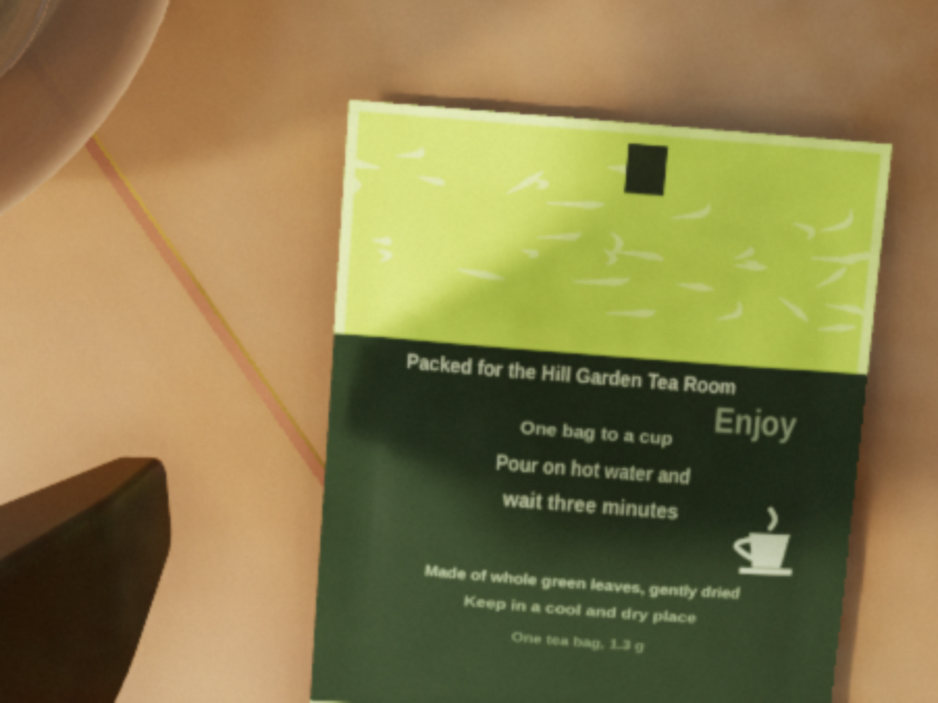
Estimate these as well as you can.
For the fingertips to meet the green packet, what sideways, vertical and forward/back shift is required, in m? I'd say 0.004 m to the left, 0.007 m up and 0.020 m forward.
The spot at (421, 298): how far above or below the gripper axis, as the wrist camera sees it, in m? It's 0.016 m up.
Gripper needs to face the spot at (379, 419). What's the shift across and up/down, in m? Translate 0.024 m to the left and 0.002 m up.
Align with the spot at (421, 298): left or right? Going by the photo, left.
Figure out the distance from the fingertips to the spot at (548, 63). Measure in m. Distance is 0.055 m.
